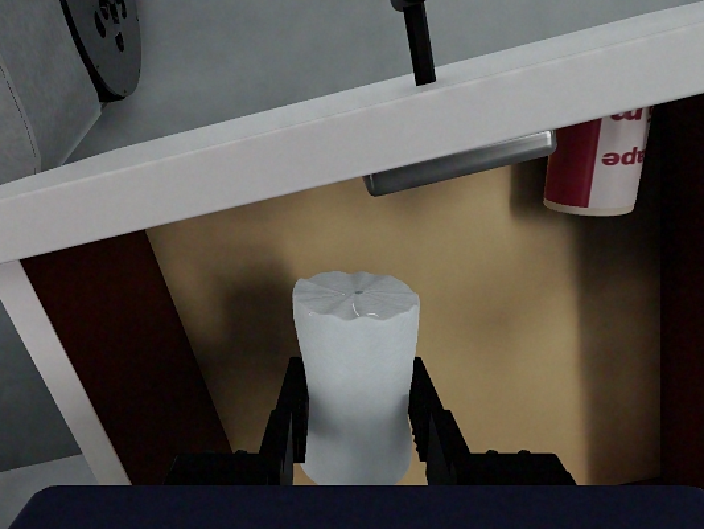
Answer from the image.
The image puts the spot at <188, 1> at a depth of 536 mm.
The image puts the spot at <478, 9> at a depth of 580 mm.
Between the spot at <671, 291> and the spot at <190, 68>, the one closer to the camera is the spot at <671, 291>.
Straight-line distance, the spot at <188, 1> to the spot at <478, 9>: 339 mm.
